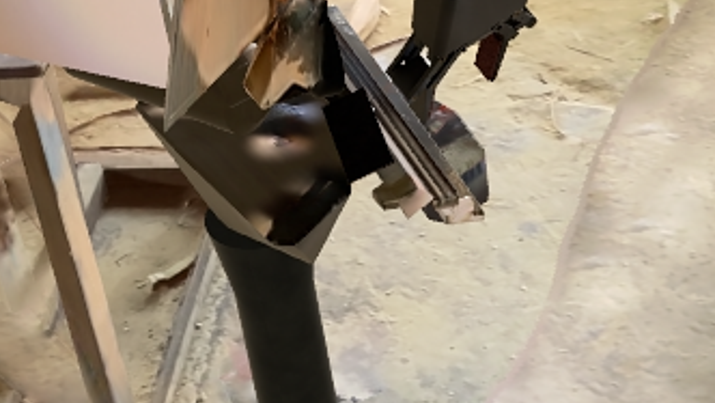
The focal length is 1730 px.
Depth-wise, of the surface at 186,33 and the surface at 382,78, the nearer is the surface at 186,33.
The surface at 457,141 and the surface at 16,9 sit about 0.5 metres from each other.
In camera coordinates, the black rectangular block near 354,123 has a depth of 1.6 metres.
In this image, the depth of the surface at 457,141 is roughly 1.7 metres.
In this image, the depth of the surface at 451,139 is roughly 1.7 metres.
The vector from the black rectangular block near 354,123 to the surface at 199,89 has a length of 0.2 metres.
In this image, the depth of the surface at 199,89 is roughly 1.5 metres.
